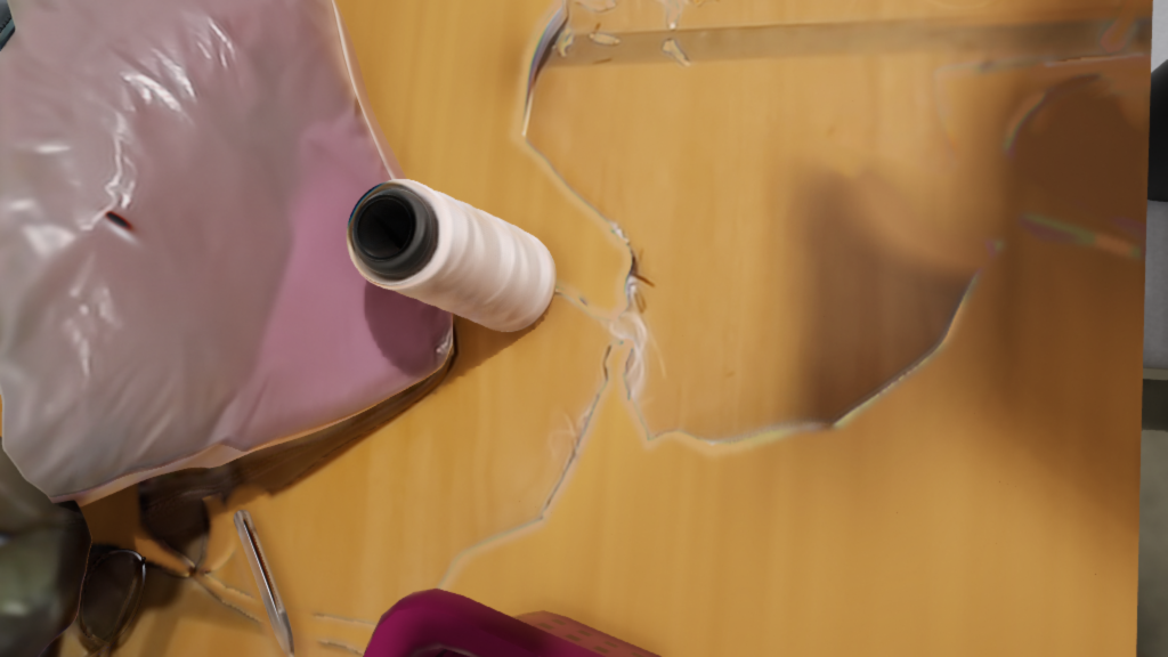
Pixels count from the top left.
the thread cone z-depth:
0.23 m
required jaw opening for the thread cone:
0.04 m
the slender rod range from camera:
0.35 m
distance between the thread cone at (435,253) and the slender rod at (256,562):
0.23 m
